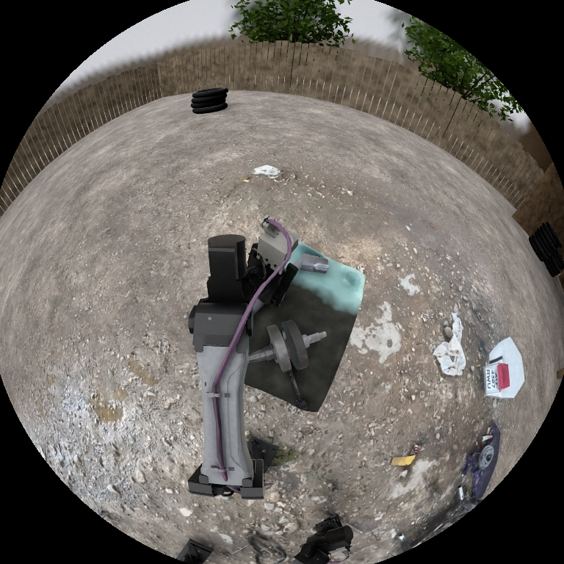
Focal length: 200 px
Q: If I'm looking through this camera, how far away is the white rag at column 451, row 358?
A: Approximately 69.9 centimetres.
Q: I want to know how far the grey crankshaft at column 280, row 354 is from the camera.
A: It's roughly 32.6 centimetres from the lens.
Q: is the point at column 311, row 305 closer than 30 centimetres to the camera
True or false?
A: false
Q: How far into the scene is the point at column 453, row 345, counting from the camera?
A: Looks like 73.2 centimetres.
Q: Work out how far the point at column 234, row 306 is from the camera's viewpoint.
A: That's 25.7 centimetres.
